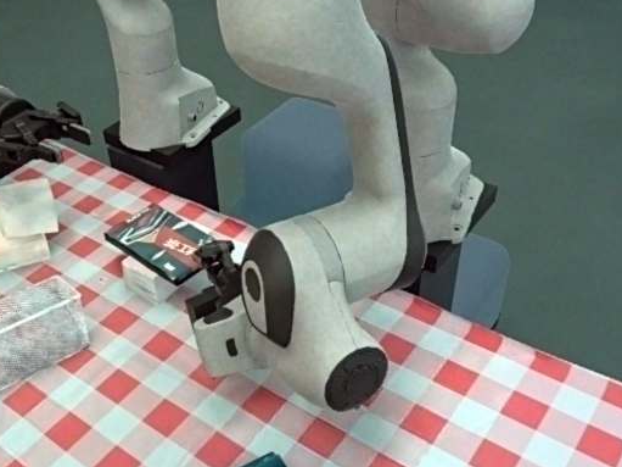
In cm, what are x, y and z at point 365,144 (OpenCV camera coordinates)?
(4.7, -8.0, 64.3)

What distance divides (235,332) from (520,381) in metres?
0.348

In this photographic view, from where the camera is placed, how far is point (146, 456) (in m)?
0.758

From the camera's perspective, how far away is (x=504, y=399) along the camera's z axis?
0.830 metres

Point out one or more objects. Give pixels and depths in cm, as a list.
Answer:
- tissue pack (17,218): 101.8 cm
- small white box (158,290): 93.6 cm

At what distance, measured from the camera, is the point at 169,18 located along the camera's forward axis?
1.145 meters

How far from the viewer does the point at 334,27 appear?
0.530 m

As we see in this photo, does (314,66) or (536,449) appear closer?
(314,66)

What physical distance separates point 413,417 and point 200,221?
0.465 meters

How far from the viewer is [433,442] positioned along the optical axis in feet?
2.568

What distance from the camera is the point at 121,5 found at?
3.639 ft

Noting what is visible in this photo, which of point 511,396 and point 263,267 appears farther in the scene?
point 511,396

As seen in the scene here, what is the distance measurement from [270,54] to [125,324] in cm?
51.4

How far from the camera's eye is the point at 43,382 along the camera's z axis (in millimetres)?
837

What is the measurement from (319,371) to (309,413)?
0.207m

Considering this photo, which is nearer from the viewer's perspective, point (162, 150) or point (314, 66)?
point (314, 66)

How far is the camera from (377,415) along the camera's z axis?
80.9cm

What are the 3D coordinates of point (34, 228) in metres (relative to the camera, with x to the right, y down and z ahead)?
(-0.413, -0.007, 1.004)
